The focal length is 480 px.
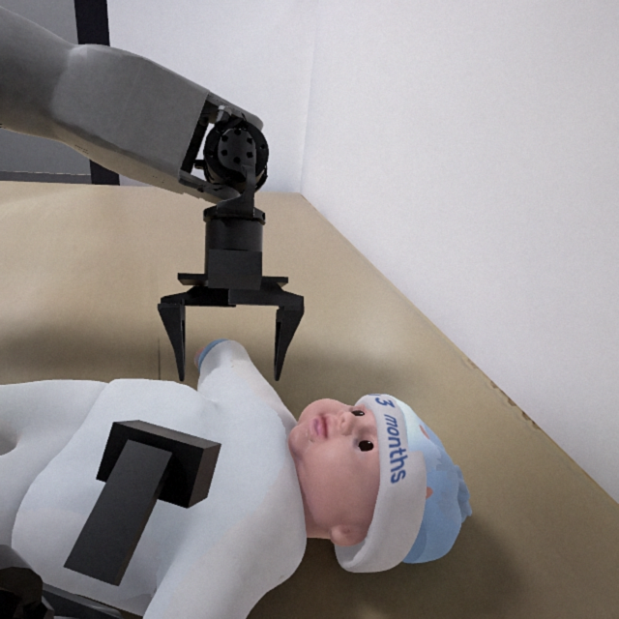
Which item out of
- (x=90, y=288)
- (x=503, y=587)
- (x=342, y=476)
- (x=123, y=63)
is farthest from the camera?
(x=90, y=288)

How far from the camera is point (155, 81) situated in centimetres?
42.6

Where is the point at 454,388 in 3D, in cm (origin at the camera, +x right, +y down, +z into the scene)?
(17.7, 9.6, 58.1)

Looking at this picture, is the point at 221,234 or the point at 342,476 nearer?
the point at 342,476

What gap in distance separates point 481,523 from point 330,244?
0.688 meters

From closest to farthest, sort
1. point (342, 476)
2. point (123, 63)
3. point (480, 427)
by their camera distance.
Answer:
1. point (342, 476)
2. point (123, 63)
3. point (480, 427)

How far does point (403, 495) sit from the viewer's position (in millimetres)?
299

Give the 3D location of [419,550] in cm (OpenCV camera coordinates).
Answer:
(7.6, 16.6, 32.8)

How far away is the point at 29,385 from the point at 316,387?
0.291 m

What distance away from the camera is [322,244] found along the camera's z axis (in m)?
1.000

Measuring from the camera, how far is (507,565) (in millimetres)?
373

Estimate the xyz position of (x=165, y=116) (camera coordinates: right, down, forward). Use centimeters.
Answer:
(-13.0, -17.4, 43.0)

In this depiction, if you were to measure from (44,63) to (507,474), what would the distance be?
56.3 centimetres

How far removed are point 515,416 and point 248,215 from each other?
0.375m

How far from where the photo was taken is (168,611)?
0.806ft

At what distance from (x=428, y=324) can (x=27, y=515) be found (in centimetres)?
57.6

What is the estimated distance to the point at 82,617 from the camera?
0.173m

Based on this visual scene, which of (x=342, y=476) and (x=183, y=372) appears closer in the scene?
(x=342, y=476)

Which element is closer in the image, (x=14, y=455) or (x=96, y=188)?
(x=14, y=455)

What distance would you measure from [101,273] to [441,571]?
0.639 metres

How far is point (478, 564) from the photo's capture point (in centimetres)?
37.1

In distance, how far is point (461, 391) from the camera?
577 mm

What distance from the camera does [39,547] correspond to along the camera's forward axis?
271mm
